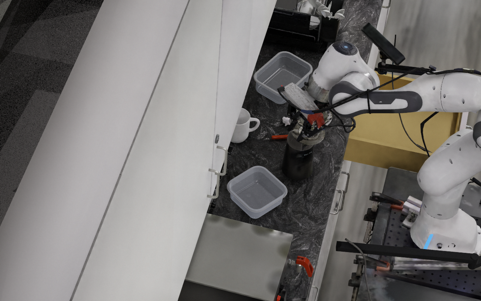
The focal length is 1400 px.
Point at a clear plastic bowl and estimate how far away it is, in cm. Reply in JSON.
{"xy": [260, 202], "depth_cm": 427.1}
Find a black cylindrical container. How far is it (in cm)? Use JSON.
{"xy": [295, 164], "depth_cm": 428.9}
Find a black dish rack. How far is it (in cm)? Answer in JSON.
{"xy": [277, 33], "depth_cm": 476.6}
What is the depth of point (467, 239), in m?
4.191
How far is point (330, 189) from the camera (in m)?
4.325
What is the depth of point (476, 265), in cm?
358.5
